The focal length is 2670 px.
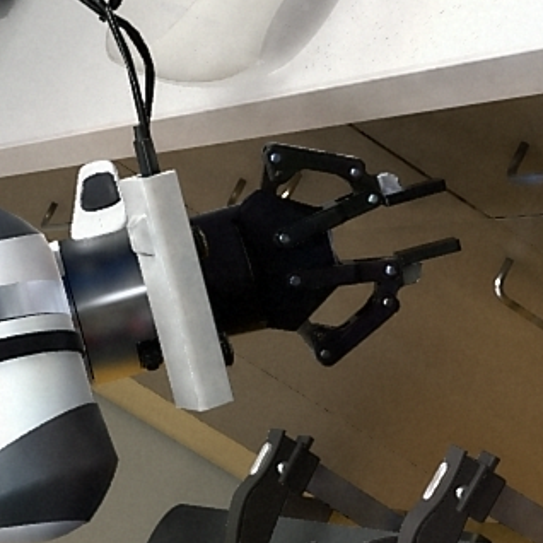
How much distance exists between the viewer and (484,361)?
2.186 m

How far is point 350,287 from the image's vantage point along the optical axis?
2.177m

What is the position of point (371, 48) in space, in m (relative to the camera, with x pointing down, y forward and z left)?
(-0.132, 1.579, -0.059)

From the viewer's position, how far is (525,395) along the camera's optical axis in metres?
2.225

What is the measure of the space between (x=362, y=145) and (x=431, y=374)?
0.571m

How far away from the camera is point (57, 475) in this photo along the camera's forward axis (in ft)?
4.621

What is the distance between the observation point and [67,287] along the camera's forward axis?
1.518m

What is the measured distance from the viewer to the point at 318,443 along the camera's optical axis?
2.889m

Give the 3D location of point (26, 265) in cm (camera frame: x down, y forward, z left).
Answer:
(-0.3, 143.7, 13.2)

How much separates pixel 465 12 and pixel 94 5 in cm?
20.6

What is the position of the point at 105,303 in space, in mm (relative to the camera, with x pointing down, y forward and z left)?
(18, 1517, 94)

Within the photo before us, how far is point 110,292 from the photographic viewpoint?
4.979 ft

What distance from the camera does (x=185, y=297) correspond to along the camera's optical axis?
1.465 meters

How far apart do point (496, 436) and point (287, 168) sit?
92.3 centimetres

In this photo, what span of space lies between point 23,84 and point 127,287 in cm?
74.8

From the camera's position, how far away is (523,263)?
187.1 centimetres

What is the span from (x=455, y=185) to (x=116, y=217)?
30.9cm

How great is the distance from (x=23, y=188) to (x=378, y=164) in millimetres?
681
